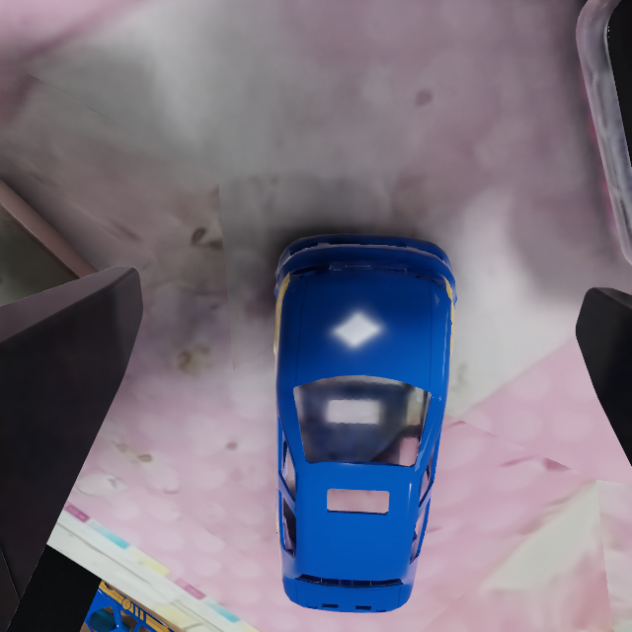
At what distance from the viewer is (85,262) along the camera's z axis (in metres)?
0.17

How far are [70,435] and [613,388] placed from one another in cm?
9.0

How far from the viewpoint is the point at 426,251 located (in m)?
0.16

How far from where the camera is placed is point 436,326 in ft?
0.49

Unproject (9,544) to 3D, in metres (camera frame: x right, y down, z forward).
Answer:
(-0.040, 0.030, 0.074)

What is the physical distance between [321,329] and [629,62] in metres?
0.10

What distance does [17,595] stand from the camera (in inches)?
3.02

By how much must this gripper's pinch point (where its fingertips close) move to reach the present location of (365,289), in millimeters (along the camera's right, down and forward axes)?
(4, -4, 36)

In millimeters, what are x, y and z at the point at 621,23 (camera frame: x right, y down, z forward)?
(67, -64, 124)

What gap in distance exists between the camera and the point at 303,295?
0.15 meters

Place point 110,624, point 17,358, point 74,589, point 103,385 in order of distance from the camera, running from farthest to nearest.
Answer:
point 110,624 > point 74,589 > point 103,385 > point 17,358

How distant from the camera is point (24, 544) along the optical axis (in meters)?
0.08

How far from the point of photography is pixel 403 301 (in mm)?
147

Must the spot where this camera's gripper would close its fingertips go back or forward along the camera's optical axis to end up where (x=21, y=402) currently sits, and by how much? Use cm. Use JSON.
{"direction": "back", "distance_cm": 3.8}

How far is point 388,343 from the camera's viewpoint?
5.91 inches

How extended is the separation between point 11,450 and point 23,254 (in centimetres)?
10.3

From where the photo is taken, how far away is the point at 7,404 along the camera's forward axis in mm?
70

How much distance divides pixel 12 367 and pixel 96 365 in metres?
0.02

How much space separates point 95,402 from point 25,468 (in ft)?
0.06

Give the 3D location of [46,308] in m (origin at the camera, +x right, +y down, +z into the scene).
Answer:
(-0.039, -0.001, 0.081)

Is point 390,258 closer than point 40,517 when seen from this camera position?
No

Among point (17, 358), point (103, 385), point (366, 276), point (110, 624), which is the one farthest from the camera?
point (110, 624)

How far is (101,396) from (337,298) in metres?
0.07

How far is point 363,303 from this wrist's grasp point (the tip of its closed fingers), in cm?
3.7

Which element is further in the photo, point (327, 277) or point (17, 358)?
point (327, 277)

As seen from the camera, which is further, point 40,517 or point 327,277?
point 327,277

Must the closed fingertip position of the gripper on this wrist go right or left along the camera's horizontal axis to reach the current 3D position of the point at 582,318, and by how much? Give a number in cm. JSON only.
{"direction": "right", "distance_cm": 4.3}
